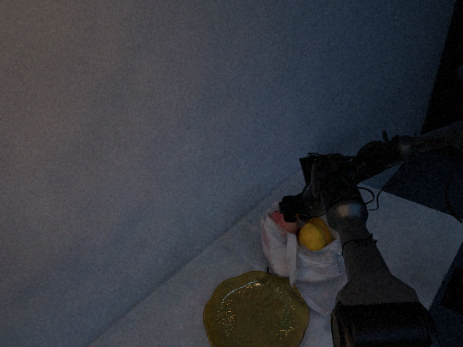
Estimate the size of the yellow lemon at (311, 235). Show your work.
Physical size ~ 6.7 cm
Edge pixels: (311, 223), (311, 250)
Apparent size = 250 - 223 = 27 px
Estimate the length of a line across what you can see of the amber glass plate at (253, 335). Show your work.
Physical size ~ 24.5 cm
Edge pixels: (207, 336), (305, 301)
Apparent size = sqrt((305 - 207)**2 + (336 - 301)**2) = 104 px
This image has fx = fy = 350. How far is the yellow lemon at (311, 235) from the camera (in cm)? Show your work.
Distance from the camera = focal length * physical size / apparent size = 350 * 6.7 / 27 = 86.9 cm
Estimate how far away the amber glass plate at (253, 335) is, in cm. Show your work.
Distance from the camera = focal length * physical size / apparent size = 350 * 24.5 / 104 = 82.5 cm
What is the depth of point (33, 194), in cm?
60.4
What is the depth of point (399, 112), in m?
2.098
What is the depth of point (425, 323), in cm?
35.8
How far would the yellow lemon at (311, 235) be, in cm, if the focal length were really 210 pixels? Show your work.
Distance from the camera = focal length * physical size / apparent size = 210 * 6.7 / 27 = 52.1 cm
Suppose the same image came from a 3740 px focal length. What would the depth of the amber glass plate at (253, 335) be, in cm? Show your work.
Distance from the camera = focal length * physical size / apparent size = 3740 * 24.5 / 104 = 881.1 cm
